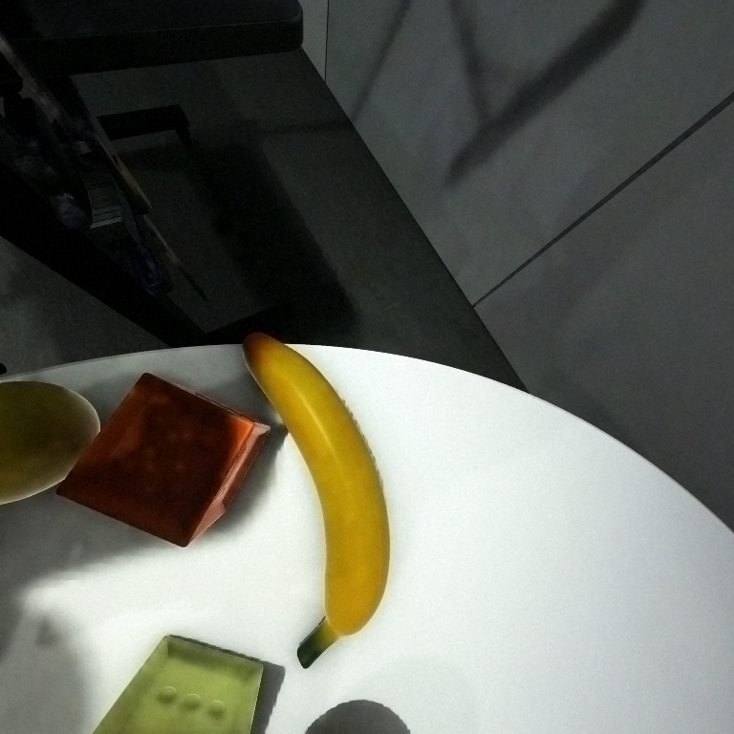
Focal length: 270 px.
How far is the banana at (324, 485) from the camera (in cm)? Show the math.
Actual size ≈ 14.5 cm
Endpoints: (300, 354), (351, 634)
Size in the image = √((351 − 300)² + (634 − 354)²) = 285 px
Depth = focal length × actual size / size in the image = 270 × 14.5 / 285 = 13.7 cm
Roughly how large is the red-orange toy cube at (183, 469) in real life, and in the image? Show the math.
Actual size ≈ 7.4 cm
Endpoints: (100, 430), (235, 494)
Size in the image = √((235 − 100)² + (494 − 430)²) = 149 px
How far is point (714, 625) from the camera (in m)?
0.204
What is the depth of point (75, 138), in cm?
17.7
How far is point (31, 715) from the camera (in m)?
0.125
